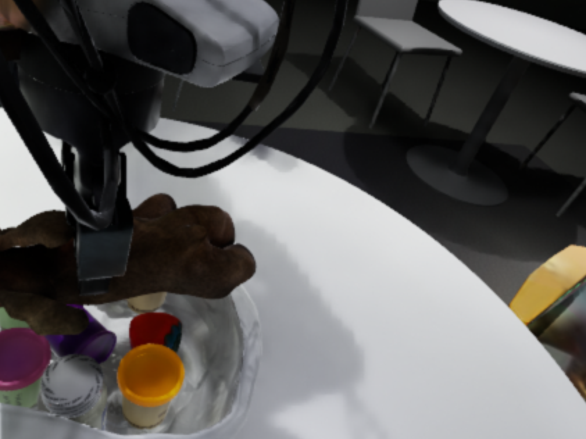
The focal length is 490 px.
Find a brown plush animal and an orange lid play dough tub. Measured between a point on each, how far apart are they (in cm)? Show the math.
Brown plush animal: at (11, 271), depth ≈ 30.9 cm
Orange lid play dough tub: at (143, 421), depth ≈ 38.0 cm
Gap in the image plane ≈ 14.4 cm
Depth gap = 38.0 - 30.9 = 7.1 cm
Total distance = √(gap in the image plane² + depth gap²) = √(14.4² + 7.1²) = 16.1 cm
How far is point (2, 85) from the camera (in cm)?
11.1
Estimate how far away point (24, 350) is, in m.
0.370
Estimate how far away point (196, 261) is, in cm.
32.7
